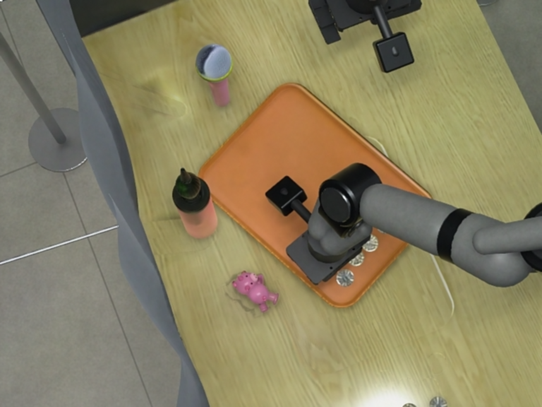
farther from camera: point (39, 42) or the pink balloon pump at (200, 218)? -> Farther: point (39, 42)
Depth estimate for the pink pig toy at (250, 282), please. -> 5.8 feet, roughly.
Please compute the straight-line distance between the pink balloon pump at (200, 218) and the pink pig toy at (250, 282). -> About 0.4 feet apart.
Camera distance of point (204, 19)? -> 6.2 feet or so.
Checking: how far is the pink toy microphone at (215, 61) from my camera right now? -> About 5.5 feet from the camera.
What's the depth to point (299, 403)? -> The depth is 5.7 feet.
